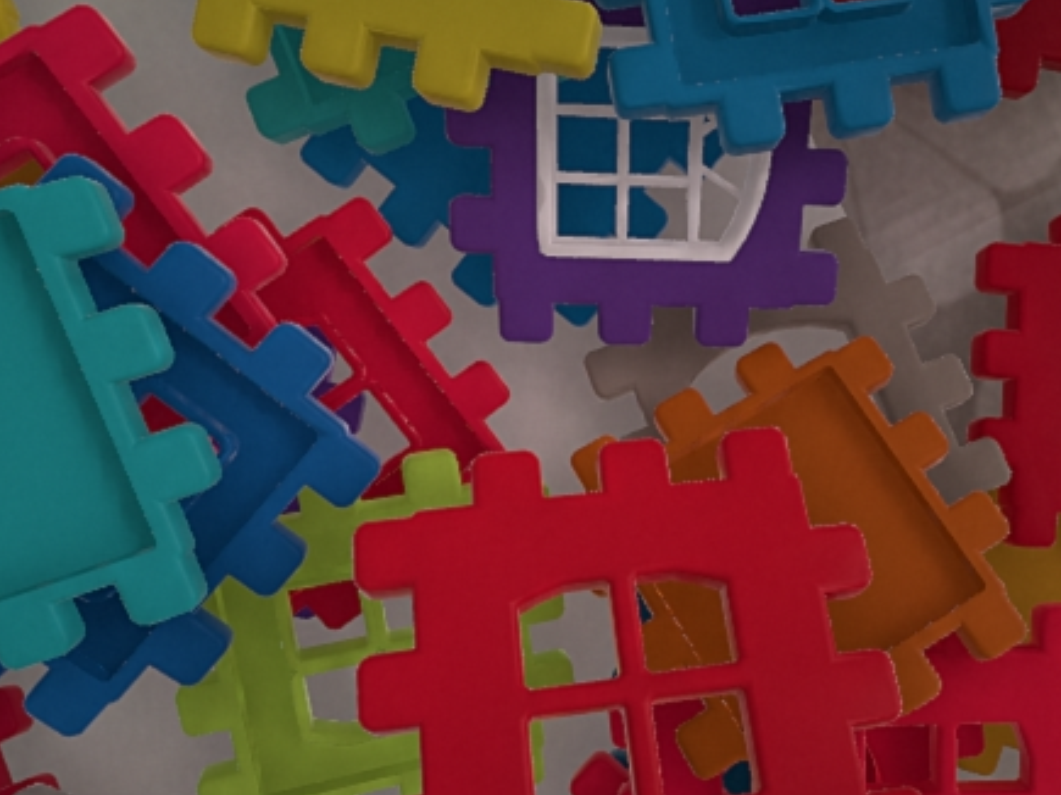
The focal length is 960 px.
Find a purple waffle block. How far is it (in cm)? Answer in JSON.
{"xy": [764, 235], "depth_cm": 13.6}
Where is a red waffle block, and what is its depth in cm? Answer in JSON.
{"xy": [471, 552], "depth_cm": 10.2}
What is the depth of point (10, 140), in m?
0.11
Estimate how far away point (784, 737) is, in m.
0.10
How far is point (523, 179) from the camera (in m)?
0.13
